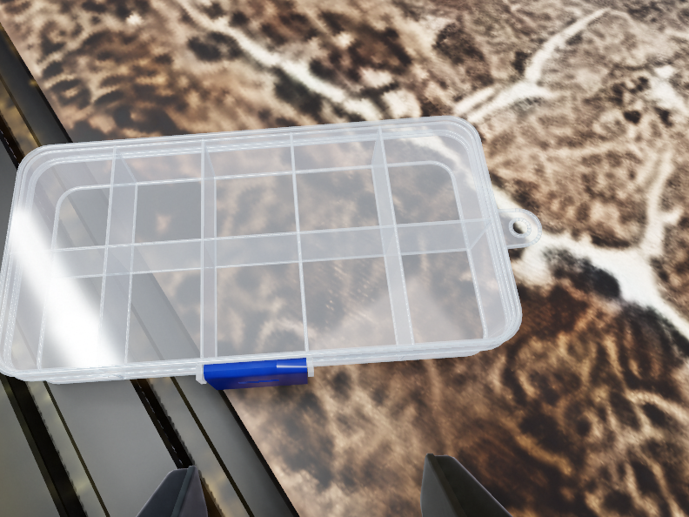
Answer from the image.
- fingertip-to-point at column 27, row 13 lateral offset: 10 cm to the left
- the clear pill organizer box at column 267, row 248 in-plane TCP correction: 1 cm to the left; 2 cm up
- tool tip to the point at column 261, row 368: 3 cm
